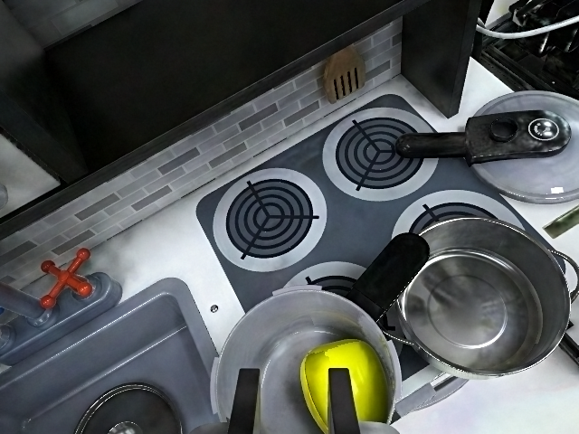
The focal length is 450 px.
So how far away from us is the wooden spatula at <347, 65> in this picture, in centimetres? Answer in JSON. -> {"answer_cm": 43.6}
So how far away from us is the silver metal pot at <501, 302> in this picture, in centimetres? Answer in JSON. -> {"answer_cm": 36.8}
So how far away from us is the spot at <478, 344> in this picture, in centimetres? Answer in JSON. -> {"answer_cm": 35.7}
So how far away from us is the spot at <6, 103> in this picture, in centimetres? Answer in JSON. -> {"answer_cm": 19.3}
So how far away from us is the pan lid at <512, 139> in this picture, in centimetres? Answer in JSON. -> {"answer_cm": 41.2}
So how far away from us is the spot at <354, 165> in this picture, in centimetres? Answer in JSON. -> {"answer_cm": 46.1}
